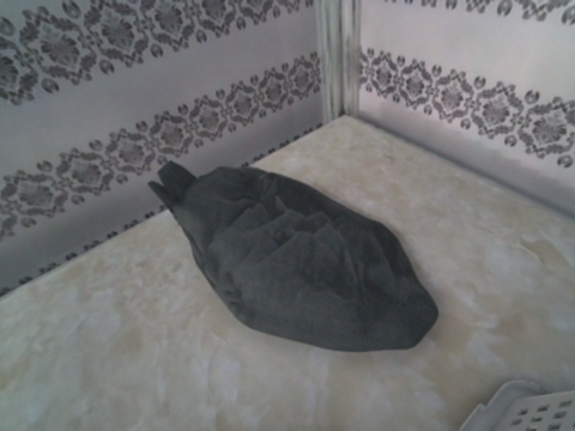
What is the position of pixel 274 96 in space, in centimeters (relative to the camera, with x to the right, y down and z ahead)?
(-1.9, -20.2, 48.7)

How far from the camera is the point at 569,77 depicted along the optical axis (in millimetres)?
265

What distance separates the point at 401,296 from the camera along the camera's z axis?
23.3cm

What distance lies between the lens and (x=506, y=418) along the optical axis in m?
0.180

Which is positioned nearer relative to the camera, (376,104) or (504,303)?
(504,303)

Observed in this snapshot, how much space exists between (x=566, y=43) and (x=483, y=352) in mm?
298

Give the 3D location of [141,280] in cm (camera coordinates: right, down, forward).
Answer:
(-16.8, 7.6, 34.6)

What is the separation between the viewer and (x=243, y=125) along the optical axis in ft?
1.588

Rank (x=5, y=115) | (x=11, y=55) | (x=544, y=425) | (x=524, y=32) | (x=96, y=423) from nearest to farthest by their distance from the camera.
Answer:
(x=544, y=425) < (x=96, y=423) < (x=524, y=32) < (x=11, y=55) < (x=5, y=115)

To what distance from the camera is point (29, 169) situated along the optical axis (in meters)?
0.360

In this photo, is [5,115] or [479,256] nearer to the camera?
[479,256]

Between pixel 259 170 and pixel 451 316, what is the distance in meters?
0.274

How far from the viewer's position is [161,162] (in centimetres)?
44.2

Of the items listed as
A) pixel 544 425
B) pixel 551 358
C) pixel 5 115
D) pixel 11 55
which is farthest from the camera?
pixel 5 115

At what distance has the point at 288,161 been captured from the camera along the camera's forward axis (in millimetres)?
455

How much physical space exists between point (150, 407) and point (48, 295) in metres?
0.205

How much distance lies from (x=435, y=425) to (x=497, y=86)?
357 millimetres

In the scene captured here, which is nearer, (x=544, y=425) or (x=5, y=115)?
(x=544, y=425)

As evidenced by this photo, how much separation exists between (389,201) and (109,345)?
0.349 metres

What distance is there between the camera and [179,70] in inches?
15.26

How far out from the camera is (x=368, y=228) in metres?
0.289

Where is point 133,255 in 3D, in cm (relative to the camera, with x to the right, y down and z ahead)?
(-19.2, 5.0, 37.5)

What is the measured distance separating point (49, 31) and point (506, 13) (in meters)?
0.467
